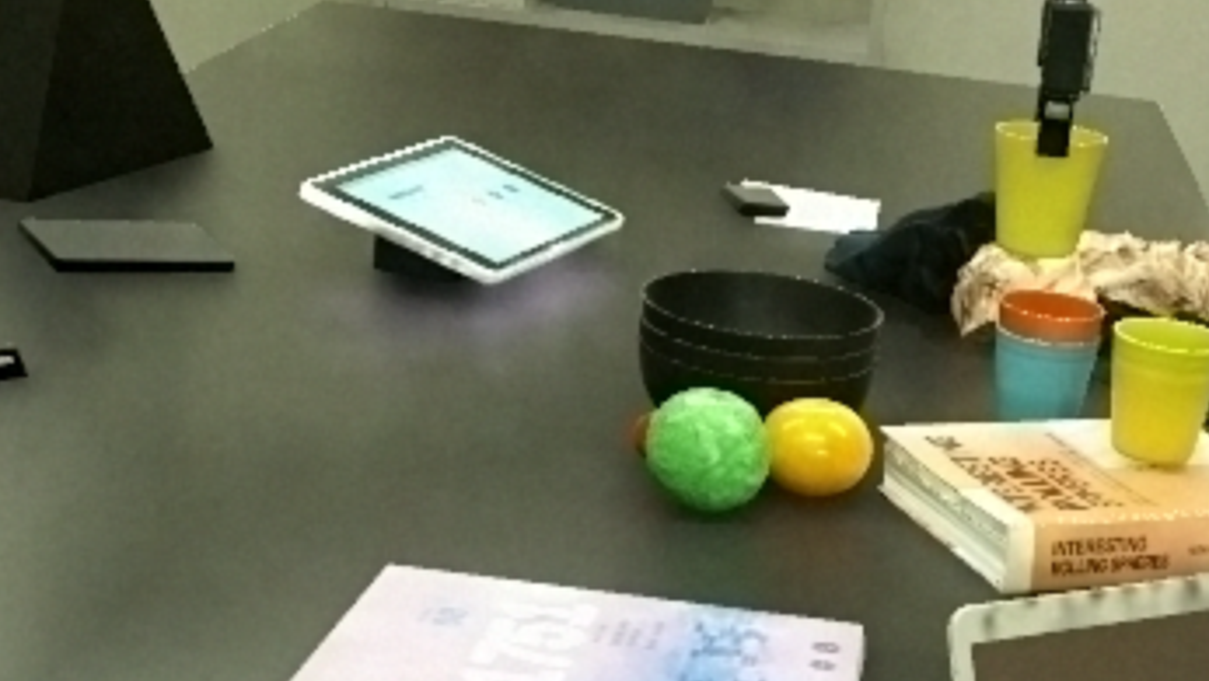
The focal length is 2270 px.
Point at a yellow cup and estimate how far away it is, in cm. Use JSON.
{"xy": [1057, 207], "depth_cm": 156.1}
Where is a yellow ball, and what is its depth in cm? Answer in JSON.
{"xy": [833, 448], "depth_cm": 149.1}
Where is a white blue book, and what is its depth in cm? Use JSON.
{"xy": [714, 672], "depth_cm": 120.4}
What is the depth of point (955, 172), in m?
2.57
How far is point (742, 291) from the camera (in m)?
1.67
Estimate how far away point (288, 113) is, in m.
2.46
